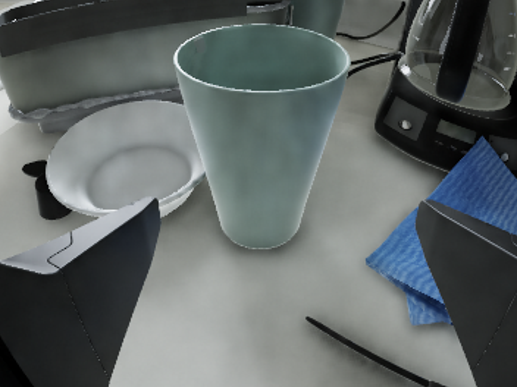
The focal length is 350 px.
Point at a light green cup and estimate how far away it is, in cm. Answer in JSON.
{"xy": [287, 85], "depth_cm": 22.4}
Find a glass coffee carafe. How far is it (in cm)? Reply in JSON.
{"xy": [464, 65], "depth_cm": 23.1}
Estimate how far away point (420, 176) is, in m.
0.296
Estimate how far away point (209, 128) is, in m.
0.160
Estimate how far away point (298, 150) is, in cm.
16.8
